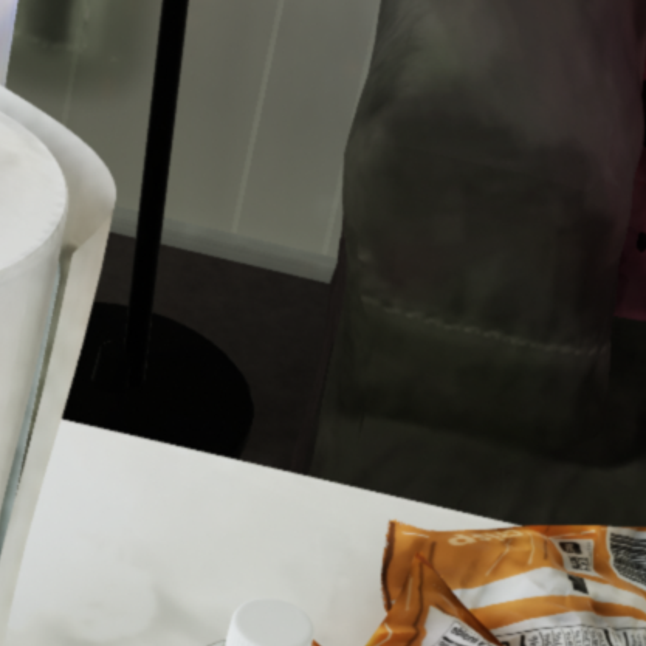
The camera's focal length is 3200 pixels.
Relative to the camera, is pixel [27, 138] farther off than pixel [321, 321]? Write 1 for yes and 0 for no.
0

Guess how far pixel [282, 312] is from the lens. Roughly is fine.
2.9 metres

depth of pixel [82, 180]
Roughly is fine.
1.1 metres

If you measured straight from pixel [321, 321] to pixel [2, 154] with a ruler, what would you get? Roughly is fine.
1.8 metres

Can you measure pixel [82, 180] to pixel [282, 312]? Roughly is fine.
1.8 metres

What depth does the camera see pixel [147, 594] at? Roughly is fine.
1.4 metres

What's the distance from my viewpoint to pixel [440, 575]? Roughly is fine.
1.4 metres

